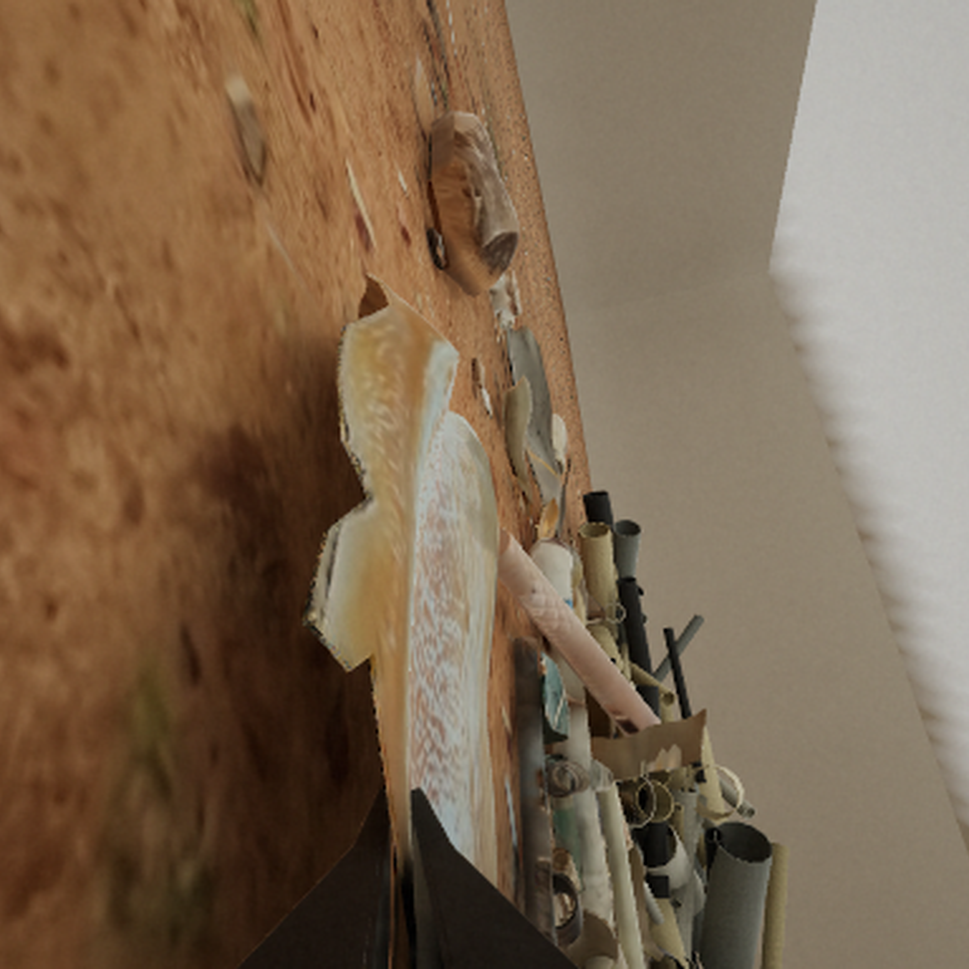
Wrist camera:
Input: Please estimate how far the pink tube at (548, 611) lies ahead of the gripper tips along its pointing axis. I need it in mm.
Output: 414
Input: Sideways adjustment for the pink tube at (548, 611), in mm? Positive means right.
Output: 130
